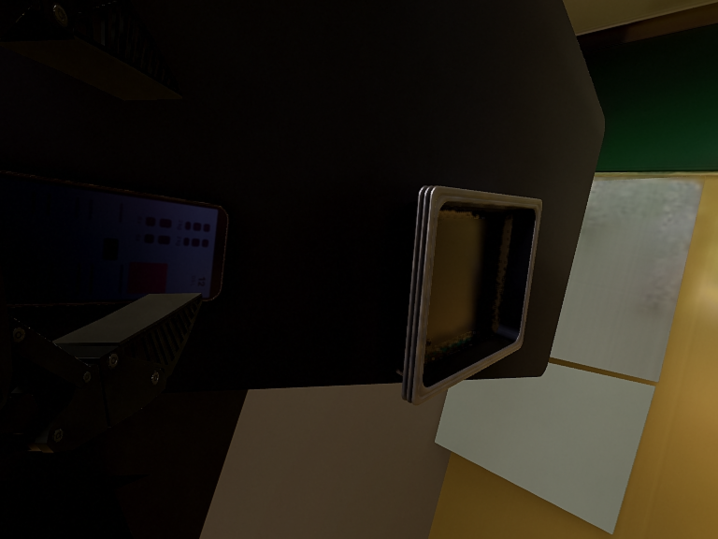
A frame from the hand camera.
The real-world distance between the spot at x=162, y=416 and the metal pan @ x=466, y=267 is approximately fifty-nine centimetres.
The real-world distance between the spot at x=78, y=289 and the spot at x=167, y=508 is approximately sixty-six centimetres.
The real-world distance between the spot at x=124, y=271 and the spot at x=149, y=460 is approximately fifty-seven centimetres.
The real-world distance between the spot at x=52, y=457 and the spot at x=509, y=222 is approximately eighty-two centimetres.
